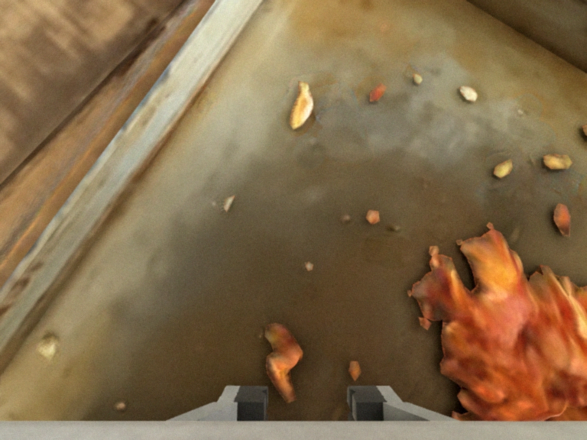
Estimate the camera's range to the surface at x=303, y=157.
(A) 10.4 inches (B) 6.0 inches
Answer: B
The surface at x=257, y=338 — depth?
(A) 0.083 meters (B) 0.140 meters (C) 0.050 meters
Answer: B
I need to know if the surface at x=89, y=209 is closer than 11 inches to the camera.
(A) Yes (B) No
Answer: A
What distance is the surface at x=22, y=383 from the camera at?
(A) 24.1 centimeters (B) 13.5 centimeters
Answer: B
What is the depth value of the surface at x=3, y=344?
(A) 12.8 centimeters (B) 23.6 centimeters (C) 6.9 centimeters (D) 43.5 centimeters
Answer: A
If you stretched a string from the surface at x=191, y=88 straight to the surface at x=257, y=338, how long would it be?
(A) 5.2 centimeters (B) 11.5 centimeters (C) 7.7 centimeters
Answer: B
